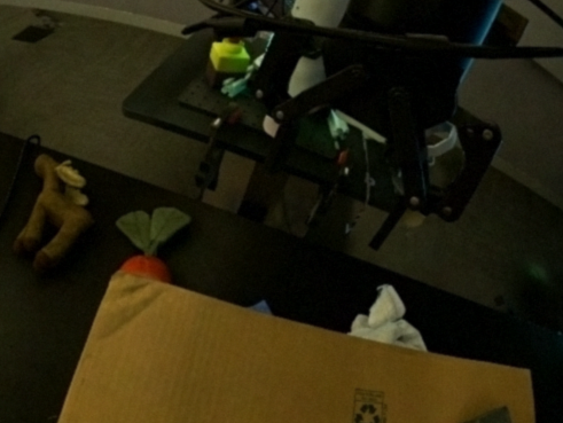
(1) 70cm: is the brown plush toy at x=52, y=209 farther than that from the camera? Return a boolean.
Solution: false
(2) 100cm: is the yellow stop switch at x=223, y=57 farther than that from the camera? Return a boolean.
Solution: false
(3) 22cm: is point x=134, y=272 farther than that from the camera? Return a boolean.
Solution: true
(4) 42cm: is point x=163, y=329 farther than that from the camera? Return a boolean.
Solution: false
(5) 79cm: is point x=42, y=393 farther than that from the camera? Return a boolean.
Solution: false
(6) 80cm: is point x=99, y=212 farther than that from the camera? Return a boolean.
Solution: false
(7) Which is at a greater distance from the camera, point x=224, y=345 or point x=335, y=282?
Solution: point x=335, y=282
